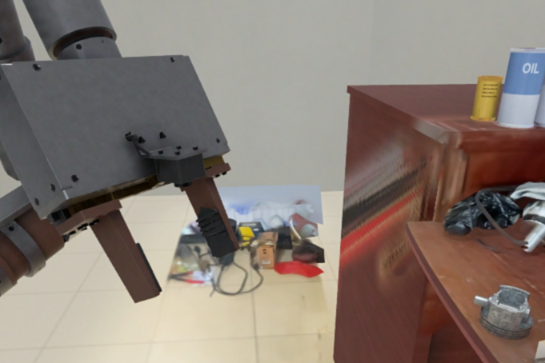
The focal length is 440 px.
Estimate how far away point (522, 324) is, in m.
0.45
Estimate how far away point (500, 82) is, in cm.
72.3
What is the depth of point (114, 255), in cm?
28.9
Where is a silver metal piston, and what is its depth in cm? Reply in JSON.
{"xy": [508, 316], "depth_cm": 43.6}
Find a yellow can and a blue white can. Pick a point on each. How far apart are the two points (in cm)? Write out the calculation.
Yellow can: at (483, 102), depth ≈ 73.5 cm
Blue white can: at (511, 112), depth ≈ 68.4 cm
Difference in the image plane ≈ 3.5 cm
Depth difference = 73.5 - 68.4 = 5.1 cm
Distance = √(difference in the image plane² + depth difference²) = √(3.5² + 5.1²) = 6.2 cm
